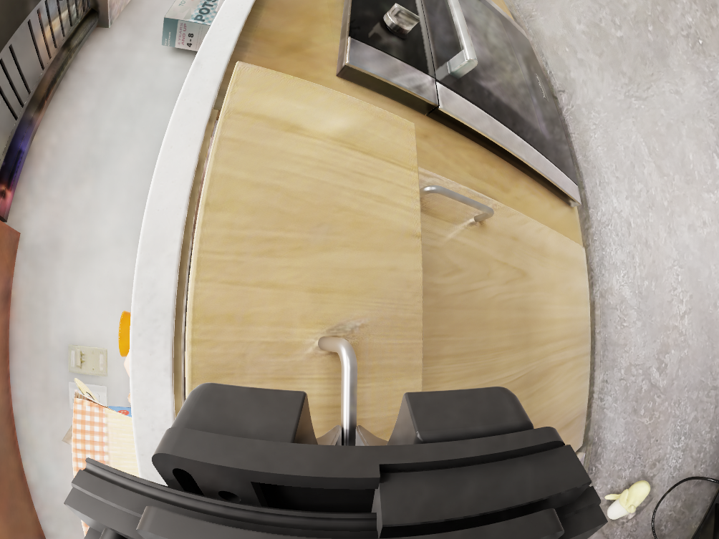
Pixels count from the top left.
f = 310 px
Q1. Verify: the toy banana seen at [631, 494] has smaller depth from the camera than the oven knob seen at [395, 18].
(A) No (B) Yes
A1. (A)

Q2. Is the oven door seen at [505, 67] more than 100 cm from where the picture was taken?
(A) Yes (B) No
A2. (B)

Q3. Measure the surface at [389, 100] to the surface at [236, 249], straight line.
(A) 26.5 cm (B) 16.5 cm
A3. (A)

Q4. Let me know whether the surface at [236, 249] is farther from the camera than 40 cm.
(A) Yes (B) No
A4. (B)

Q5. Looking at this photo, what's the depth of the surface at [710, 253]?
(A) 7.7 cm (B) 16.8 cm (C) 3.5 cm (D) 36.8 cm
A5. (D)

